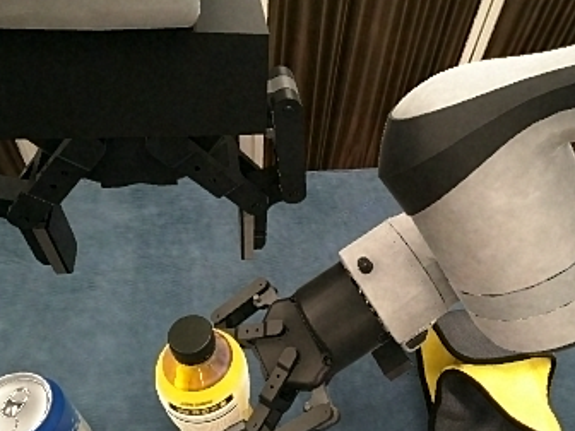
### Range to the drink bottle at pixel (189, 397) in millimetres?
about 312mm

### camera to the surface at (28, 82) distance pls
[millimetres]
about 100mm

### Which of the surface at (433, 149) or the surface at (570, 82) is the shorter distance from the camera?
the surface at (570, 82)

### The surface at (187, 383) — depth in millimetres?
about 311mm

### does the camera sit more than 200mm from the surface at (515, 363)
yep

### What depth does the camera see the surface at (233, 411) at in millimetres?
about 340mm

